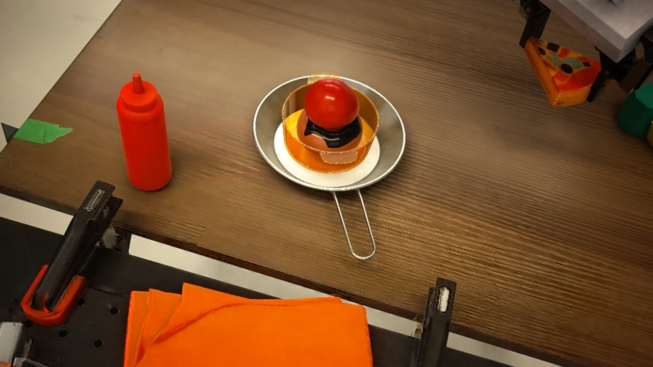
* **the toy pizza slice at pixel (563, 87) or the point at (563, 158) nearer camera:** toy pizza slice at pixel (563, 87)
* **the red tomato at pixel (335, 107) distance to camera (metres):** 0.544
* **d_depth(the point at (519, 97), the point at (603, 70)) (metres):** 0.166
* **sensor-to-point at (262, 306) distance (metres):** 0.479
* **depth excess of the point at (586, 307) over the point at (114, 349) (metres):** 0.082
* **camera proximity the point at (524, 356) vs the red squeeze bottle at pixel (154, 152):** red squeeze bottle at pixel (154, 152)
